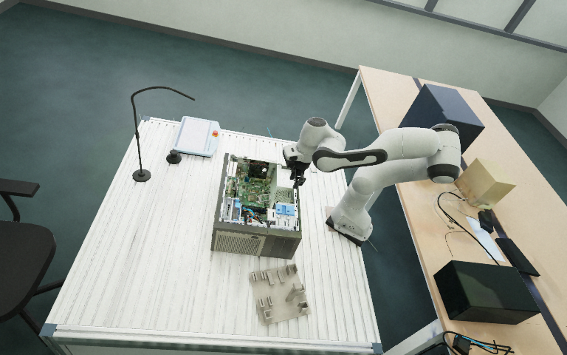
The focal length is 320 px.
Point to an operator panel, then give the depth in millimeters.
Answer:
(201, 141), 1774 millimeters

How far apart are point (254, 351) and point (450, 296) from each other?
92.6 centimetres

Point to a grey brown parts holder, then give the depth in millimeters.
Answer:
(277,298), 1285 millimeters

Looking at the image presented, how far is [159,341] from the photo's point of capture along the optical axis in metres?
1.092

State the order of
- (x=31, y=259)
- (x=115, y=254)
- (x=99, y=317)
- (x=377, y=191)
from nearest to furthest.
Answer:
(x=99, y=317)
(x=115, y=254)
(x=31, y=259)
(x=377, y=191)

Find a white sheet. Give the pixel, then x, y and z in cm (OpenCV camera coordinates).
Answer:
(483, 234), at (118.8, 33.9, 190.5)

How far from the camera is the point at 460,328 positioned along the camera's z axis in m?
1.446

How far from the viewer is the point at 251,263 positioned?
1.371 meters

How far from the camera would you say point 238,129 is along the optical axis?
325.0cm

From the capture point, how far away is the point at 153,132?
1.779 meters

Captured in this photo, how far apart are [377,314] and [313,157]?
1.559 m

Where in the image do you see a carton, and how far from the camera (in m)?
[478, 176], 2.008 m

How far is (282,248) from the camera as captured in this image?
135.8 centimetres

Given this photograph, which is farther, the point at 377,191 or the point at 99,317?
the point at 377,191

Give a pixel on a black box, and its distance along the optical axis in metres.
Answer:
[469, 297], 1.378 metres

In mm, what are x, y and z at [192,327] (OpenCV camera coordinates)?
(-325, 533, 1146)

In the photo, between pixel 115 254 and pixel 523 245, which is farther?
pixel 523 245

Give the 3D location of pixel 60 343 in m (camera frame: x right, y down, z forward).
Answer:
(-0.747, 0.556, 1.079)

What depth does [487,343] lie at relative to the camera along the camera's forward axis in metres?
1.401

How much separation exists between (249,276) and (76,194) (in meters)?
1.681

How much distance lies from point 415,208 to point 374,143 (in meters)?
1.000

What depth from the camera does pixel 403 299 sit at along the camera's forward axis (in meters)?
2.343
